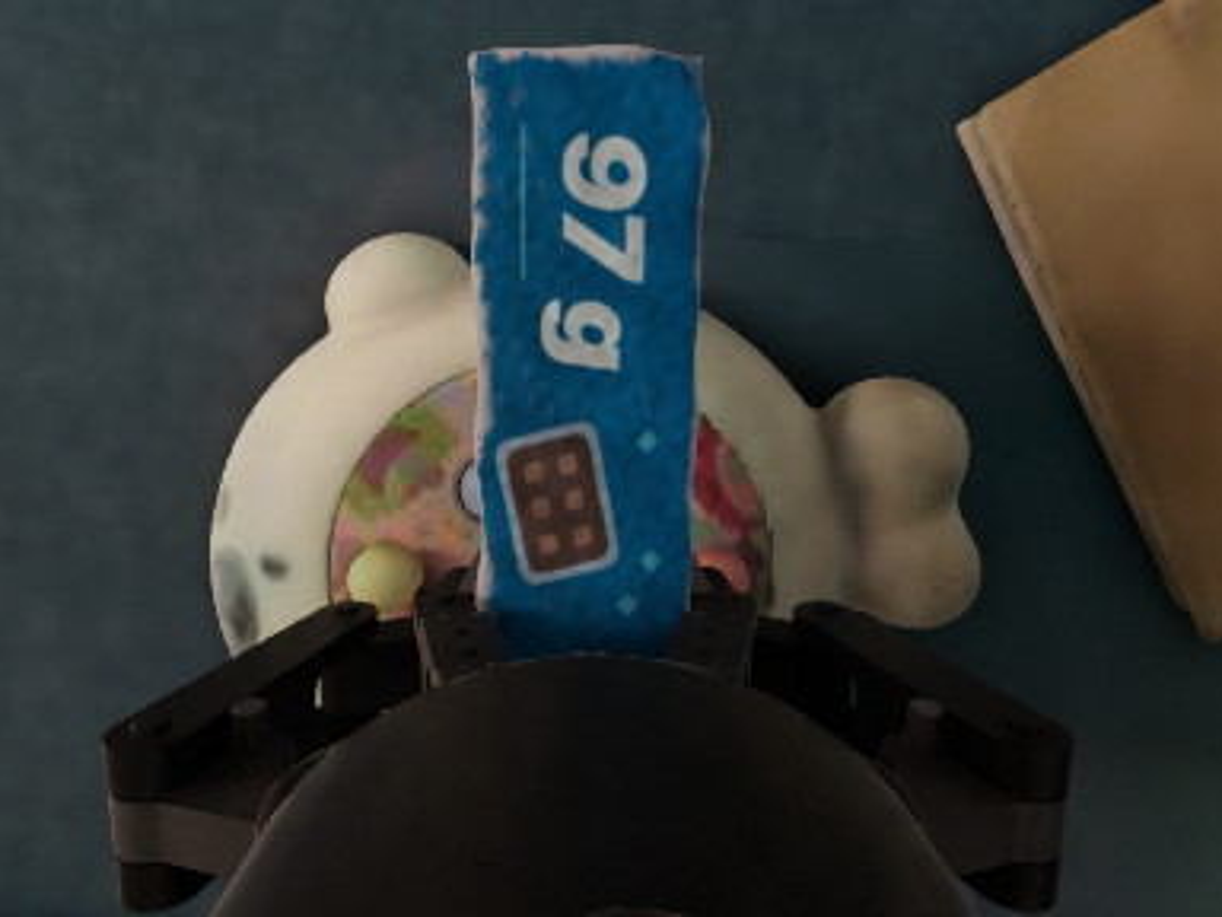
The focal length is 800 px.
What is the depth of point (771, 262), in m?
0.29
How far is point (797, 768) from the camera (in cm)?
6.2
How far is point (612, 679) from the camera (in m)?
0.07
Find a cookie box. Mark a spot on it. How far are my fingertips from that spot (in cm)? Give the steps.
Where the fingertips would meet: at (584, 592), depth: about 20.3 cm
Cookie box: at (622, 167), depth: about 15.0 cm
Ahead = object depth - fingertip depth = 15.0 - 20.3 = -5.3 cm
Right of the fingertips: about 0.7 cm
Down from the fingertips: about -8.9 cm
Total distance = sqrt(ahead^2 + right^2 + down^2) = sqrt((-5.3)^2 + 0.7^2 + (-8.9)^2) = 10.4 cm
